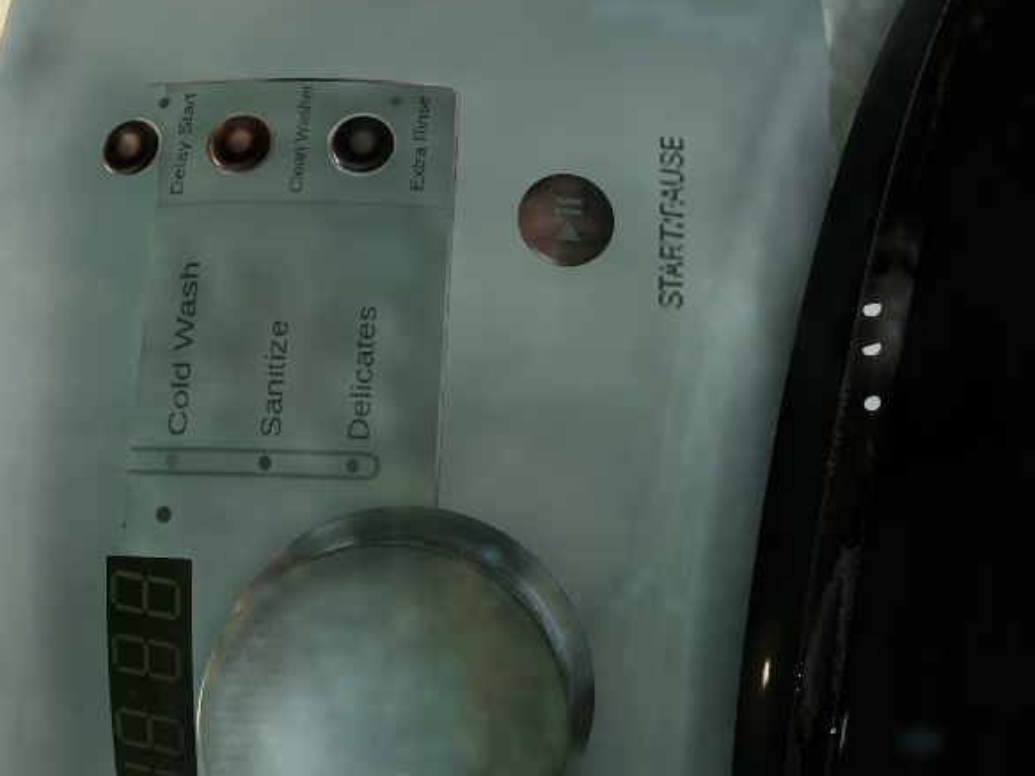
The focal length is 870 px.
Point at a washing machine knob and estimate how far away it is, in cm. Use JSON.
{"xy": [357, 665], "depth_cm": 10.8}
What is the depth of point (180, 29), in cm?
12.5
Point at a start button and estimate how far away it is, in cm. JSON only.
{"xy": [554, 212], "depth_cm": 13.3}
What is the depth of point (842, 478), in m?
0.128
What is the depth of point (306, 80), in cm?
12.8
